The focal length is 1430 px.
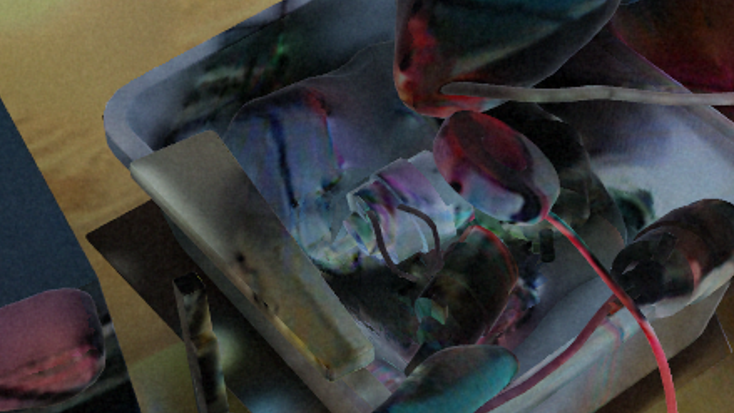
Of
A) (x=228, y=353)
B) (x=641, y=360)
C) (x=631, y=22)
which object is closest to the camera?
(x=641, y=360)

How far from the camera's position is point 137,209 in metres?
0.98

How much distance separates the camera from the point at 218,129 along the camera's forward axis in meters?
0.94

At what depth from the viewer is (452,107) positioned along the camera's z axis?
79.3cm

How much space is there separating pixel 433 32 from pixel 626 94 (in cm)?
12.2

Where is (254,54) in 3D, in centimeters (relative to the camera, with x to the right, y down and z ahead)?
(-7.3, -9.9, 93.2)

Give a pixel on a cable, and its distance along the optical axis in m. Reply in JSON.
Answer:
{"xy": [552, 94], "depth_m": 0.759}

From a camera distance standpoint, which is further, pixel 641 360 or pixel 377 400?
pixel 641 360

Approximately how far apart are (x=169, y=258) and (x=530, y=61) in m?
0.30

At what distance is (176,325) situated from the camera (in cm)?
92.3

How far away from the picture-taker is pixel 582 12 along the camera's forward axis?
0.81 meters

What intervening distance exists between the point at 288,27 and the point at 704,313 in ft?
1.06

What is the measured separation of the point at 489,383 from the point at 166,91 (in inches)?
12.35

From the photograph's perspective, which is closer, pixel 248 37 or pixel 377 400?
pixel 377 400

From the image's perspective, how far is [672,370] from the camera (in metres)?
1.02

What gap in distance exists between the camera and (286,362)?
2.907 feet

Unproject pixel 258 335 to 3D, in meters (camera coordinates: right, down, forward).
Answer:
(-0.069, 0.082, 0.916)

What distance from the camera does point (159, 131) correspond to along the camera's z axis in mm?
914
